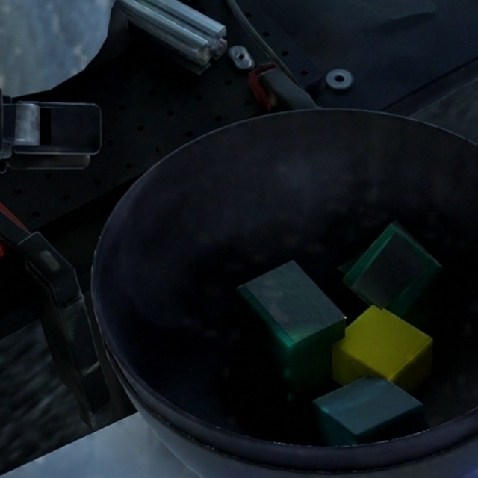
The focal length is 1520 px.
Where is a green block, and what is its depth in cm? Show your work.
Pixel: (418, 295)
Endpoints: (367, 248), (435, 317)
Size in the image = √((435 - 367)² + (317 - 248)²) = 97 px
Actual size ≈ 3.8 cm
Depth = focal length × actual size / size in the image = 1520 × 3.8 / 97 = 59.5 cm
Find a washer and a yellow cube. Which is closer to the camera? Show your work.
Washer: pixel (331, 77), depth ≈ 113.8 cm
Yellow cube: pixel (408, 367), depth ≈ 56.5 cm
Comparison: 56.5 < 113.8
Closer to the camera: yellow cube
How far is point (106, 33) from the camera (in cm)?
112.7
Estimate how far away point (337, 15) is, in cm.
118.2
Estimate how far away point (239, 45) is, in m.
1.15
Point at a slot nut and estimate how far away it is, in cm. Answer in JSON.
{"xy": [242, 67], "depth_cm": 113.0}
